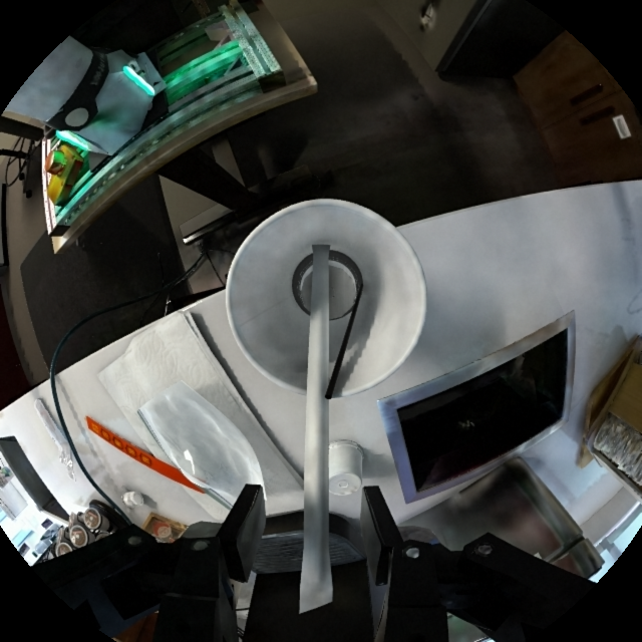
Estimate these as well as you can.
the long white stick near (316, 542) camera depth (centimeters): 7.7
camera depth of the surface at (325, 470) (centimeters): 9.6
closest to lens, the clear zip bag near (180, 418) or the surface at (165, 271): clear zip bag near (180, 418)
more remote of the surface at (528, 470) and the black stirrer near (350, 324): surface at (528, 470)
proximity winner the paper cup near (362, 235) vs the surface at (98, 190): paper cup near (362, 235)
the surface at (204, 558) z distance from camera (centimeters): 4.1
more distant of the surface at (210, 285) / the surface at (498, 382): surface at (210, 285)
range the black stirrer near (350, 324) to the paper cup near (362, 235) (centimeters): 5.5
